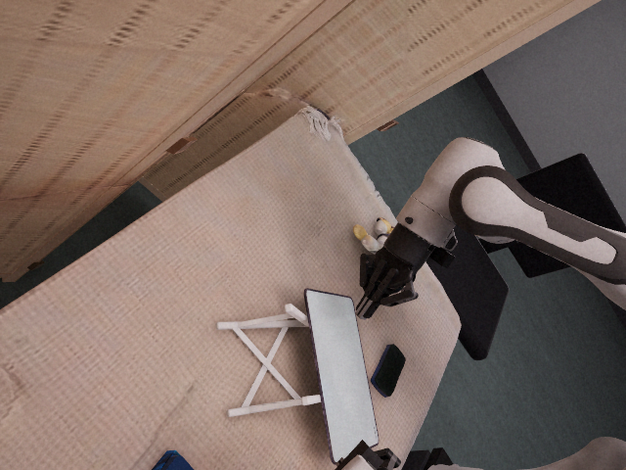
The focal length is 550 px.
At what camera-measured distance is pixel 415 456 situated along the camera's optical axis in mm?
1197

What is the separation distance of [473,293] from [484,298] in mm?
77

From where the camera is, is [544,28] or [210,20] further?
[544,28]

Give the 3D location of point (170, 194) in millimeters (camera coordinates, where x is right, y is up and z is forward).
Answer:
(-455, 130, 1746)

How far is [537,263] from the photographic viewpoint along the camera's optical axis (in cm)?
227.0

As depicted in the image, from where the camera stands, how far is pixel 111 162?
877mm

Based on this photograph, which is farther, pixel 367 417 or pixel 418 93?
pixel 418 93

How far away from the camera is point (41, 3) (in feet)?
1.720

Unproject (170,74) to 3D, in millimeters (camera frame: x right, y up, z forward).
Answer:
(-177, 198, 677)

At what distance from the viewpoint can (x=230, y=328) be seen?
0.922 metres

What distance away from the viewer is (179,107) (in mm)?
755

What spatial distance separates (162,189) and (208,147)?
292 millimetres

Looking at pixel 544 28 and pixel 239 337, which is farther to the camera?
pixel 544 28

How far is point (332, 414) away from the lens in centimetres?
93.4

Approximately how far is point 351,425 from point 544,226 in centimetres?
50.4

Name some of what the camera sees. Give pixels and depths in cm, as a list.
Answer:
- white board (346, 411): 98.9 cm
- black block (388, 369): 115.0 cm
- folding stand (295, 400): 88.3 cm

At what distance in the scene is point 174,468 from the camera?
29.46 inches

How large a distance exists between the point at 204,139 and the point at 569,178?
1347 millimetres
